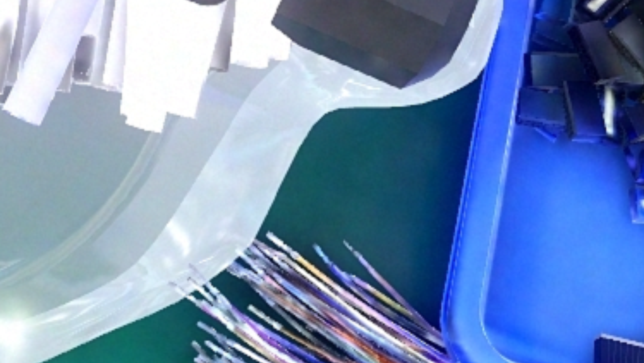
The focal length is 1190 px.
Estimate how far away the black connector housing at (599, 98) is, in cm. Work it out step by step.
True span ≈ 4.4 cm
Opposite edges: (581, 24), (611, 147)
Span in the image = √((611 - 581)² + (147 - 24)²) = 127 px
Distance = focal length × true span / span in the image = 1190 × 4.4 / 127 = 41.2 cm
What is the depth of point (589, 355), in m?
0.380
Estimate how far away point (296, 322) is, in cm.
36.6
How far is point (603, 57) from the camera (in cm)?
41.0
